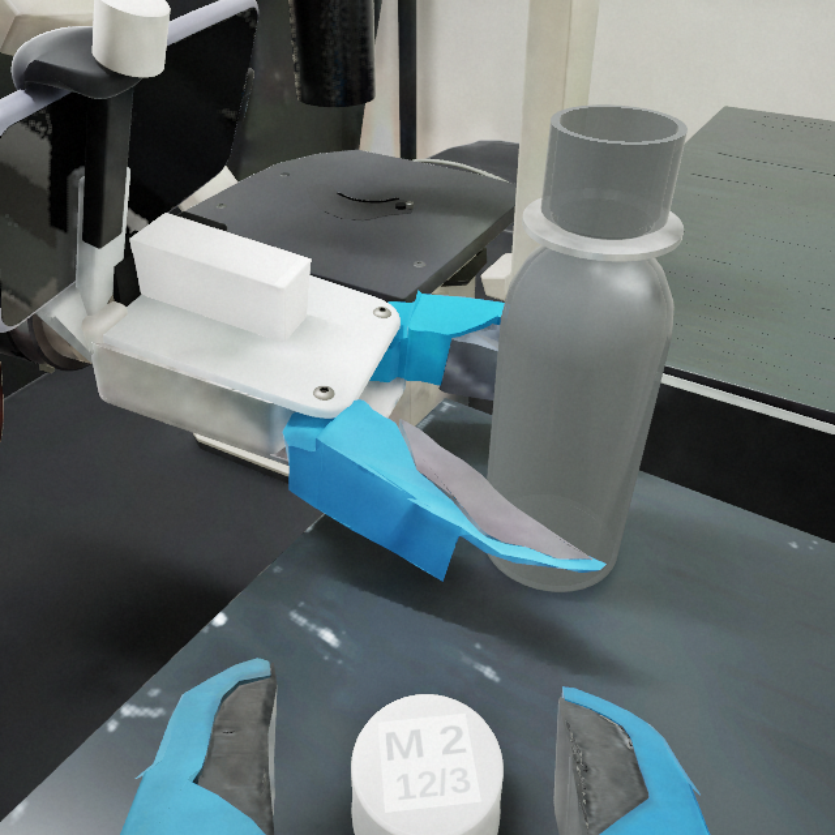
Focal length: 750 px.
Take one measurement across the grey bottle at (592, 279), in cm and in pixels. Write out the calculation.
Physical size ~ 15.8 cm
Opposite edges: (548, 590), (618, 105)
Apparent size = sqrt((618 - 548)**2 + (590 - 105)**2) = 490 px
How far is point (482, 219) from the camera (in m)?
0.466
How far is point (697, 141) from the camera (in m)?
0.676
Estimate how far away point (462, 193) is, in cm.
50.1
